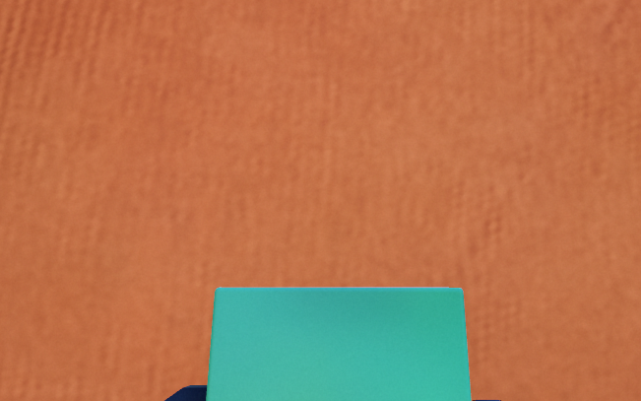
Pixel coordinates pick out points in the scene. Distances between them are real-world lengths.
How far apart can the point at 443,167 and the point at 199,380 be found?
0.070 m

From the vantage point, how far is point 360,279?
0.213m

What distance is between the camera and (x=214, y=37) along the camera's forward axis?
0.232 m

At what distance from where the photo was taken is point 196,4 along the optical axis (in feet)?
0.771

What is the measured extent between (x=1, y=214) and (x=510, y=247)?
0.111 metres

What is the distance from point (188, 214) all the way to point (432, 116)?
0.191ft

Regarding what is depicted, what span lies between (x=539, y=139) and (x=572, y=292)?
3.5 cm

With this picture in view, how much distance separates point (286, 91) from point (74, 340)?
2.83 inches

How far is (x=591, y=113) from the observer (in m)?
0.223

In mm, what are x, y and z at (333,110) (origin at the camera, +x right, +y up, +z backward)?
(3, 20, -226)

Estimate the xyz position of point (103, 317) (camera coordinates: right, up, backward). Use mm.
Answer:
(-46, -25, -213)

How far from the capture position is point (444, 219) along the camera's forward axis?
0.709ft

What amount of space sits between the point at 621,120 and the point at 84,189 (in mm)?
120

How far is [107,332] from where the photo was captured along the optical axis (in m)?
0.212

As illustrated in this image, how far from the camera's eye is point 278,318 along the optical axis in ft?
0.390

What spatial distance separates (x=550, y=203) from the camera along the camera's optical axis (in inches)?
8.54

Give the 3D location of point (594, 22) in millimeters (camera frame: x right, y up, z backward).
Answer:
(63, 41, -230)

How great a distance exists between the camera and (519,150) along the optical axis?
0.723ft
